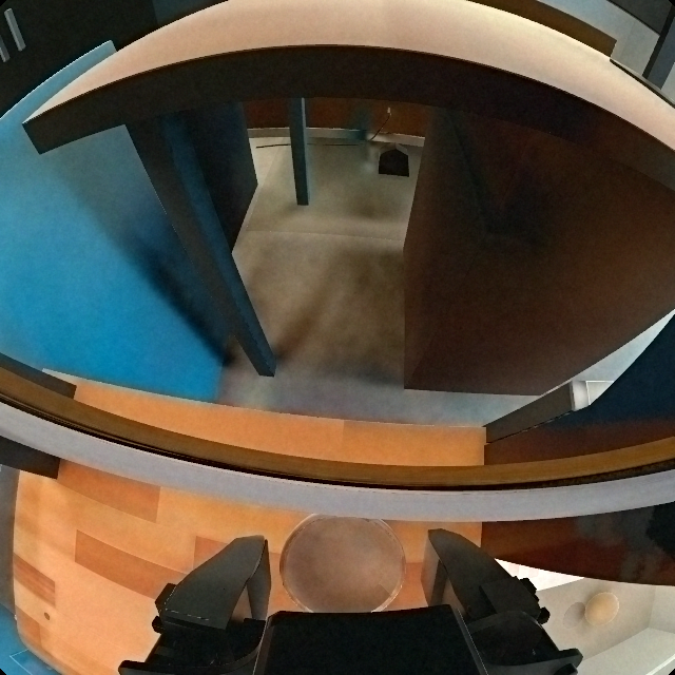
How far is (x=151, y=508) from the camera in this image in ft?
0.587

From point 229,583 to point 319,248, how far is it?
95.9 cm

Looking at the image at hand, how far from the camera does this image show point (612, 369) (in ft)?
2.609

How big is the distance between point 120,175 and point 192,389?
43.8 cm

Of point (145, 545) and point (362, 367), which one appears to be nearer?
point (145, 545)

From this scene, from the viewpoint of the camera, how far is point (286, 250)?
3.143 feet

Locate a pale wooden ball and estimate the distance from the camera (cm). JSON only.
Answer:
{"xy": [593, 603], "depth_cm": 18.5}

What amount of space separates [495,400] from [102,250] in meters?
0.879

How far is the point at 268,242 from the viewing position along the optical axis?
0.973m

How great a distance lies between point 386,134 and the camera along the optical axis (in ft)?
3.956

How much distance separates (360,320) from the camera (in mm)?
857

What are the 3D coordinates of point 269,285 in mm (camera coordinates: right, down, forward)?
(-193, -148, 902)

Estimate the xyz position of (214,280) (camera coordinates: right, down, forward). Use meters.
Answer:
(-0.167, -0.078, 0.418)

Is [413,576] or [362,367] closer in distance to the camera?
[413,576]

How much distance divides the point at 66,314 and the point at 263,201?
0.881 meters

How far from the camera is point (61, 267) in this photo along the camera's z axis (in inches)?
11.28

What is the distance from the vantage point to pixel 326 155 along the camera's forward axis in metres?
1.186

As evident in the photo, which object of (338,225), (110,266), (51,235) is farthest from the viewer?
(338,225)
